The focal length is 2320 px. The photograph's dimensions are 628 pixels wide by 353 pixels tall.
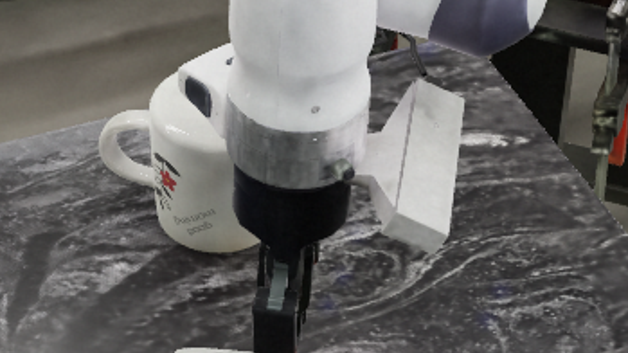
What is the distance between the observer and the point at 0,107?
10.940 feet

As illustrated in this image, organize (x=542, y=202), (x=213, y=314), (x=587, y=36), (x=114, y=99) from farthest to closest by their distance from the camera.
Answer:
(x=114, y=99), (x=587, y=36), (x=542, y=202), (x=213, y=314)

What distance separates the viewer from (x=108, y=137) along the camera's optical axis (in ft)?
5.53

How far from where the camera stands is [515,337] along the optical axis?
1.62 metres

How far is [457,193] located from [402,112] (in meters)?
0.27

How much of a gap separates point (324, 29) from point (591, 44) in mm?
607

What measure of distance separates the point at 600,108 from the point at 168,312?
46.3 cm

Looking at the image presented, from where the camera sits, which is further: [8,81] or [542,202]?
[8,81]

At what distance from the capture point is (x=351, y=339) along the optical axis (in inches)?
63.44

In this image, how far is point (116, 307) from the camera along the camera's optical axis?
1626 mm

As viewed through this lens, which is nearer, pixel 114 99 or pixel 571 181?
pixel 571 181

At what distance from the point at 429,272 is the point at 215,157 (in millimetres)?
183

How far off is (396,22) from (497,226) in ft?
1.07

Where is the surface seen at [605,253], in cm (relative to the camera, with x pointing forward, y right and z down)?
(169.2, 21.3, 5.6)

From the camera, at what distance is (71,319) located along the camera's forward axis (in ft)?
5.30

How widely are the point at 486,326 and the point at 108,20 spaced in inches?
77.02

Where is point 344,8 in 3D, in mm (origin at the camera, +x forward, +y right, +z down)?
(1338, 18, -97)

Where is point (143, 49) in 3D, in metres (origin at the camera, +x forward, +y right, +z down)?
(3.453, -0.254, -0.189)

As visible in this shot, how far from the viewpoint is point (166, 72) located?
3.41 metres

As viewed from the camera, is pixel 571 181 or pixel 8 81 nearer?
pixel 571 181

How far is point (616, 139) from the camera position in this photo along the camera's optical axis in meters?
2.02

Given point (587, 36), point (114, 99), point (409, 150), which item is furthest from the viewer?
point (114, 99)

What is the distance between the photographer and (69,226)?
1.69m
